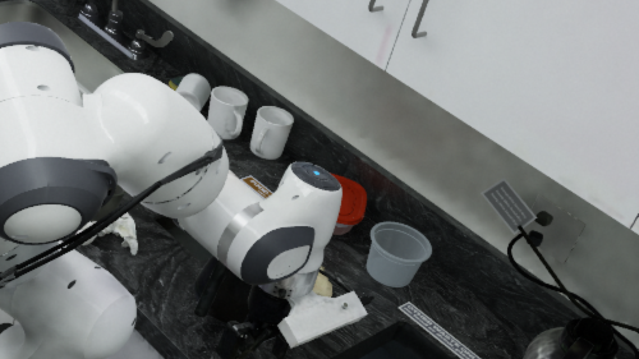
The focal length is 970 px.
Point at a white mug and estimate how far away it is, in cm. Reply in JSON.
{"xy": [225, 115], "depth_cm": 204.9}
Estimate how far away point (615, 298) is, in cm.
165.6
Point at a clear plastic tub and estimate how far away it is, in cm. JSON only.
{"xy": [392, 252], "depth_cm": 186.5}
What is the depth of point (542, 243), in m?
1.73
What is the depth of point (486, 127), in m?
1.36
